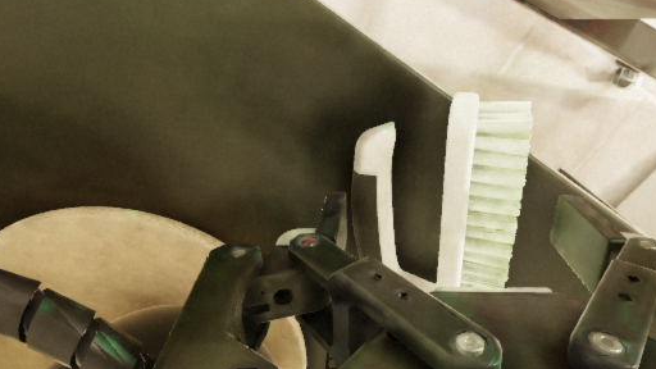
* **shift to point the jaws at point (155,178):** 13.0 cm to the left, 0.7 cm up
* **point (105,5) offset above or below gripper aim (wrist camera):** 7.8 cm up
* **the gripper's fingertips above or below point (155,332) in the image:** above
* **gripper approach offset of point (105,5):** 1.1 cm
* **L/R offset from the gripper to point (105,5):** 13.2 cm to the left
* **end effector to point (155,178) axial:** 1.2 cm
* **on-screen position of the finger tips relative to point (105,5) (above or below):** below
